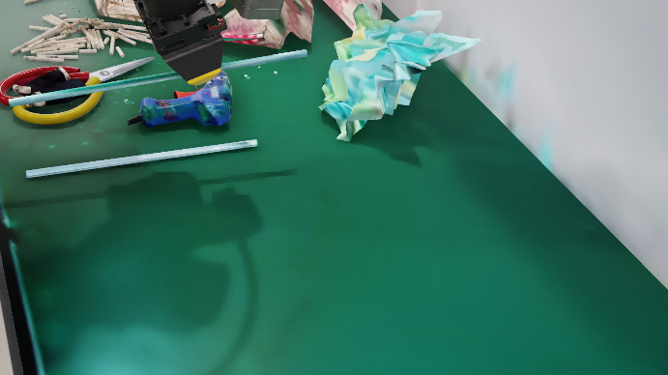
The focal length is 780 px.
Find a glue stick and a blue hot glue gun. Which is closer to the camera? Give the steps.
Glue stick: at (60, 93), depth ≈ 74.6 cm
Blue hot glue gun: at (210, 108), depth ≈ 88.8 cm
Compare the depths: 74.6 < 88.8
Answer: glue stick
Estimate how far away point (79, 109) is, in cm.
87.1
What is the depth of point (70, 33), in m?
1.020
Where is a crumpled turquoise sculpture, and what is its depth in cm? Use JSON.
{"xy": [383, 61], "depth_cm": 94.0}
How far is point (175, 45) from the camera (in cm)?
74.3
